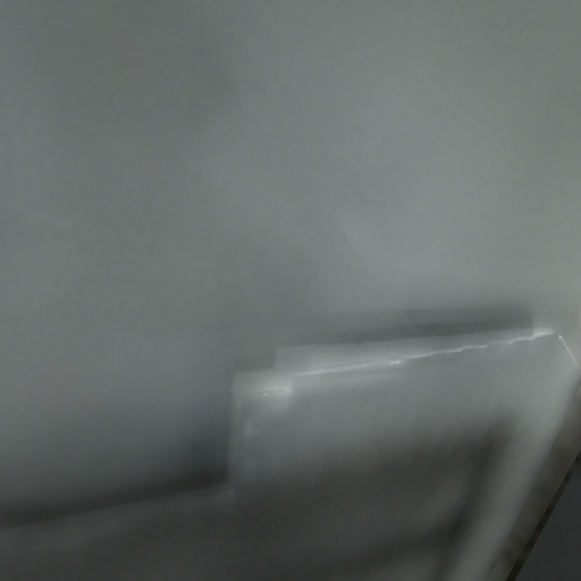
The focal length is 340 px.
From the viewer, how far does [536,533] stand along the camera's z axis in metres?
0.690

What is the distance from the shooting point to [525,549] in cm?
70.9

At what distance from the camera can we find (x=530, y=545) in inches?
27.57
